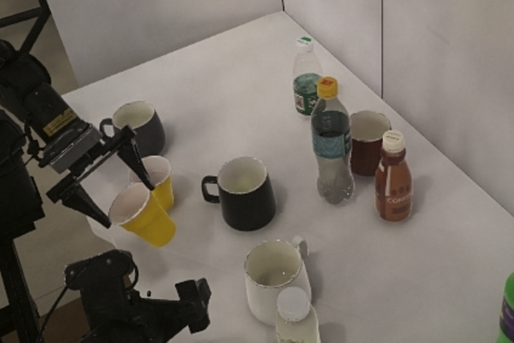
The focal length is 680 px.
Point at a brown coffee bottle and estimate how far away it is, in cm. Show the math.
Position in the image: (393, 200)
Endpoints: (375, 176), (411, 176)
Apparent size = 411 - 375 = 36 px
Actual size ≈ 5.5 cm
Distance = focal length · actual size / apparent size = 680 · 5.5 / 36 = 103.9 cm
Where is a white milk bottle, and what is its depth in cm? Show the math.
Position in the image: (300, 318)
Endpoints: (276, 315), (315, 315)
Apparent size = 315 - 276 = 39 px
Actual size ≈ 4.9 cm
Distance = focal length · actual size / apparent size = 680 · 4.9 / 39 = 85.4 cm
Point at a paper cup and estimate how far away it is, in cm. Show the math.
Position in the image: (151, 224)
Endpoints: (118, 194), (166, 243)
Apparent size = √((166 - 118)² + (243 - 194)²) = 69 px
Actual size ≈ 9.9 cm
Distance = focal length · actual size / apparent size = 680 · 9.9 / 69 = 97.6 cm
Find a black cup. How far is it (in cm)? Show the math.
Position in the image: (237, 183)
Endpoints: (228, 162), (251, 230)
Apparent size = √((251 - 228)² + (230 - 162)²) = 72 px
Actual size ≈ 11.8 cm
Distance = focal length · actual size / apparent size = 680 · 11.8 / 72 = 111.4 cm
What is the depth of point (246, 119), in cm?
132.5
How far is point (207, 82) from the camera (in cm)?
143.5
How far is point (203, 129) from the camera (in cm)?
131.9
